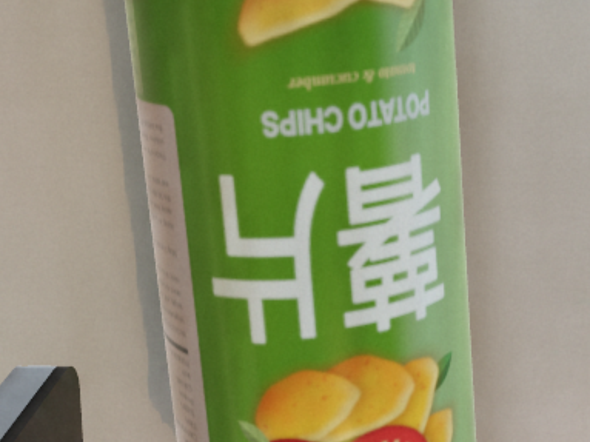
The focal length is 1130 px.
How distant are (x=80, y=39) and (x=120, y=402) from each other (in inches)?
3.72

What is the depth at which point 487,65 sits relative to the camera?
27.0cm

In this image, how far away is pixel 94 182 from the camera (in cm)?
28.7

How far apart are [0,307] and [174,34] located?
0.380 feet

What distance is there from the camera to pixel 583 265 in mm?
281

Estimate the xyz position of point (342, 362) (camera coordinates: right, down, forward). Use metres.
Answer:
(0.009, 0.027, 0.221)

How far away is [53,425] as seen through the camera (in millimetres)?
140

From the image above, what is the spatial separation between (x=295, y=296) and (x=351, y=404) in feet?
0.082

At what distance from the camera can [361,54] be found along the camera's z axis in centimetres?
20.7

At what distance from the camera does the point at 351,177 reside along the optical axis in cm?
21.2

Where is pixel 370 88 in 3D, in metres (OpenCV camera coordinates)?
(0.014, -0.025, 0.210)

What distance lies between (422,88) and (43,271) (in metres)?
0.123

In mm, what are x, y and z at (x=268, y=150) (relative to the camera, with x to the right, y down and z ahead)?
(-5, -13, 210)

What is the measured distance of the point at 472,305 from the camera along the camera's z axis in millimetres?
287

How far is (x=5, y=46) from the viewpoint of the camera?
11.03 inches

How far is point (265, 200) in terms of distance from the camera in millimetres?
213

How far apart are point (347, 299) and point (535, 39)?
0.295ft
